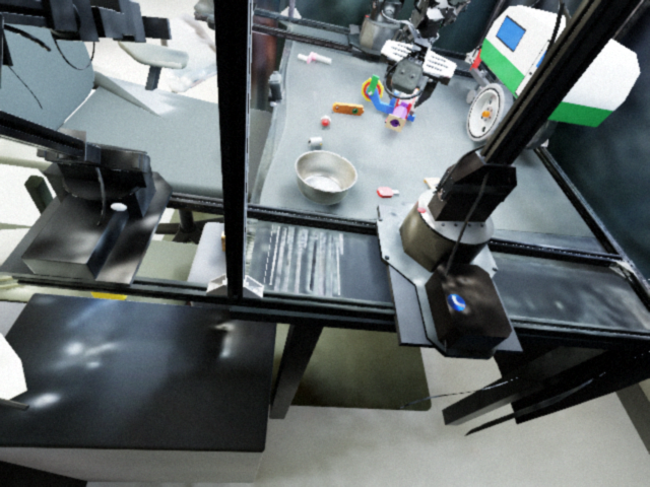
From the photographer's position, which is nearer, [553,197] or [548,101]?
[548,101]

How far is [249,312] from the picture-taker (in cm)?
45.3

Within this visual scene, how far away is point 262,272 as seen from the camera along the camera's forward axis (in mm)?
498

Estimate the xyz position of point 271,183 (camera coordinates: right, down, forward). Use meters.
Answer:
(-0.103, -0.117, 0.630)

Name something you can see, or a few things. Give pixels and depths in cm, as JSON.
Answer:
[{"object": "housing", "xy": [398, 114], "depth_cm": 78.8}, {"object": "metal bowl", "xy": [317, 171], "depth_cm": 66.9}]

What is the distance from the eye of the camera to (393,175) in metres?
0.725

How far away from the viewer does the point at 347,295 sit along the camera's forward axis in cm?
50.1

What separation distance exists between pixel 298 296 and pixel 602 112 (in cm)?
75.0

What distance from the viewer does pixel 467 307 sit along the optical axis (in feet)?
1.422

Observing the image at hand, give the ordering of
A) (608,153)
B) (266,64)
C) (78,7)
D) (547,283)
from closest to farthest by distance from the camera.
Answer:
(78,7) < (547,283) < (608,153) < (266,64)

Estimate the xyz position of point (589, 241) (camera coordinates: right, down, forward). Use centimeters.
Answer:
(57.4, -0.3, 70.8)

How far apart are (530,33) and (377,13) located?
547 mm

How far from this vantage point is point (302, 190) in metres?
0.602

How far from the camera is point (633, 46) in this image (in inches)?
28.18

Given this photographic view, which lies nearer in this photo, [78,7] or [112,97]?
[78,7]

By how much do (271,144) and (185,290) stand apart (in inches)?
15.73

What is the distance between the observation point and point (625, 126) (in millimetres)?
713

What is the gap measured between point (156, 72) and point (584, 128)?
1234 mm
